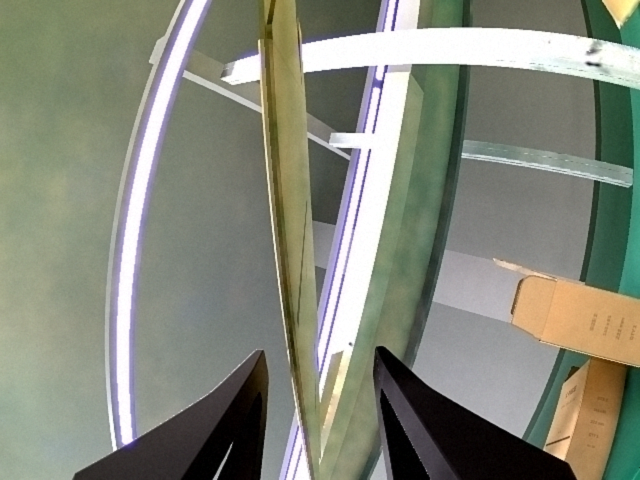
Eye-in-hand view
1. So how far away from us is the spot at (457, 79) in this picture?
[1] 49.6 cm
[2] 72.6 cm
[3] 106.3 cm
2
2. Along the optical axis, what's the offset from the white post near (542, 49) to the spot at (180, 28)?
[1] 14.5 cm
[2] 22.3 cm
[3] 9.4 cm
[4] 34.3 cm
2
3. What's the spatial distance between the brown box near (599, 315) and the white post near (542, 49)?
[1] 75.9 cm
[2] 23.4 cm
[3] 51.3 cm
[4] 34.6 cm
4
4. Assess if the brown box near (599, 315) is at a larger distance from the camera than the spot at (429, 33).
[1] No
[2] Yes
1
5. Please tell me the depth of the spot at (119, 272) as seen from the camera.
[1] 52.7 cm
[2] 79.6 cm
1
